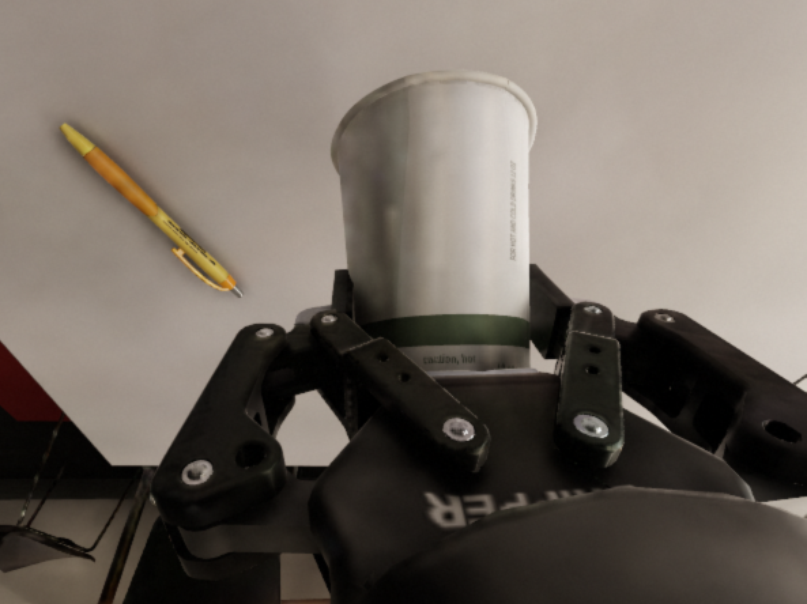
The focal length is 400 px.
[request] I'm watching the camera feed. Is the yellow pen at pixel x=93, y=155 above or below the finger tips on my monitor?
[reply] Above.
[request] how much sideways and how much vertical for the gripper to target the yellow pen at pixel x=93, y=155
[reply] Left 172 mm, up 39 mm.
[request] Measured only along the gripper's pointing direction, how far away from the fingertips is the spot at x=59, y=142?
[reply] 91 mm.
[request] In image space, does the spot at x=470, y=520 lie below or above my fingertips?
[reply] Below.
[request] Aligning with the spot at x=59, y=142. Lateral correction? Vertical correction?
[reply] Left 193 mm, up 44 mm.
